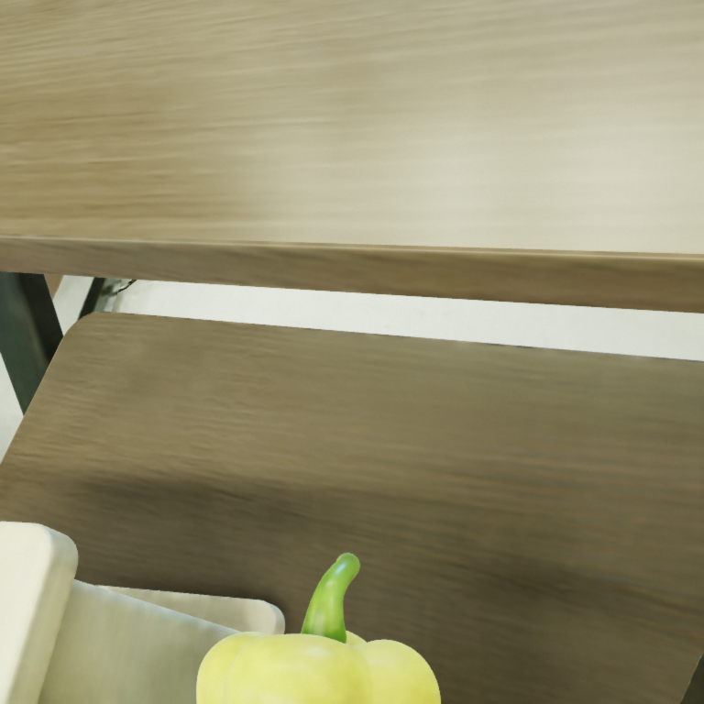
d(the surface at <190, 46>, the surface at <652, 408>) - 6.9 inches
lens-to-surface at <190, 46> distance - 7.2 inches
3D distance between the surface at <216, 481> and the surface at <683, 663> - 6.5 inches
the surface at <620, 395> camera distance - 9.2 inches
